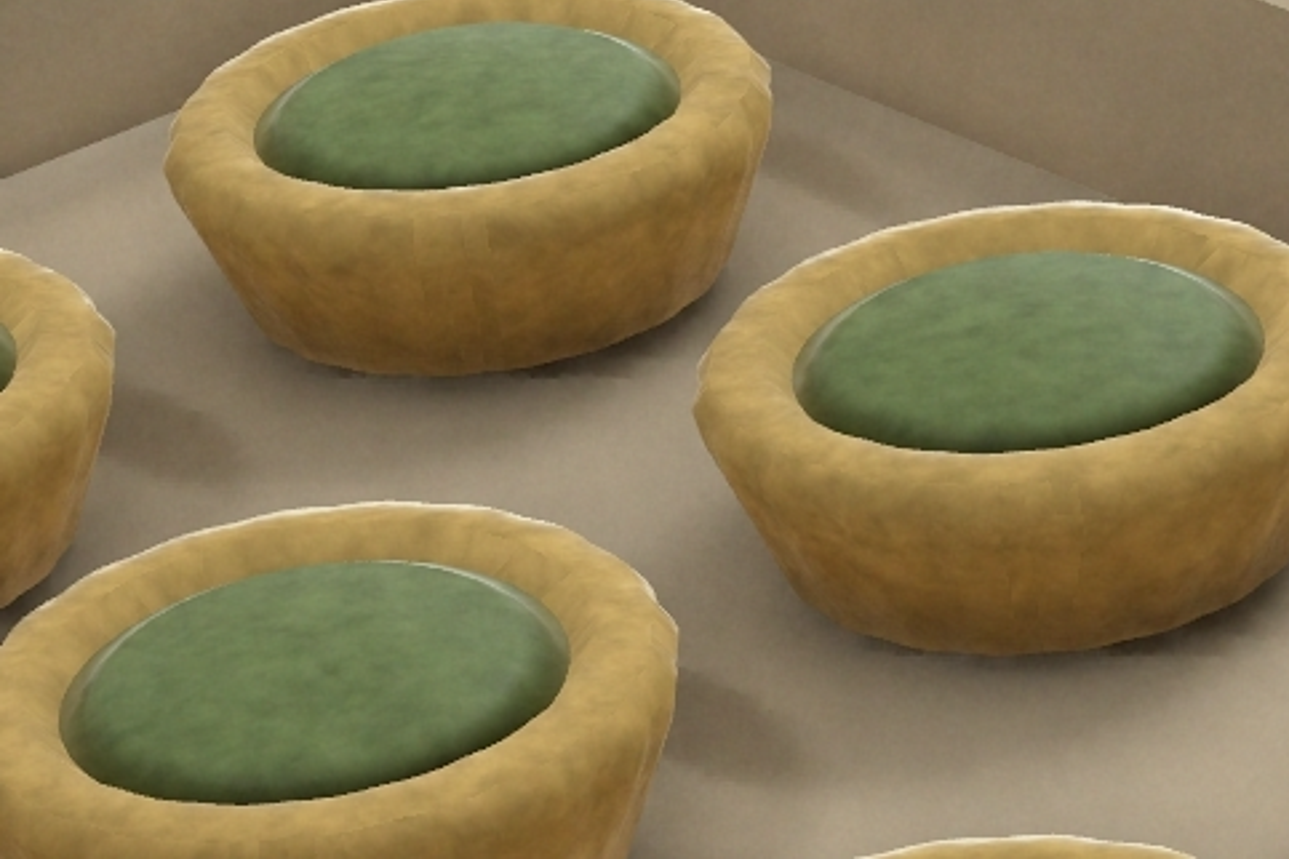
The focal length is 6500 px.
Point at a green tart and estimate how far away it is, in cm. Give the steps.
Pixel: (358, 190)
Endpoints: (184, 211), (765, 146)
Apparent size = √((765 − 184)² + (211 − 146)²) = 585 px
Actual size ≈ 4.6 cm
Distance from the camera = focal length × actual size ÷ apparent size = 6500 × 4.6 ÷ 585 = 51.1 cm
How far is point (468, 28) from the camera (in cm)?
53.8
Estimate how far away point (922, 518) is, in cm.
45.7
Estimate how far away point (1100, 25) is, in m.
0.533
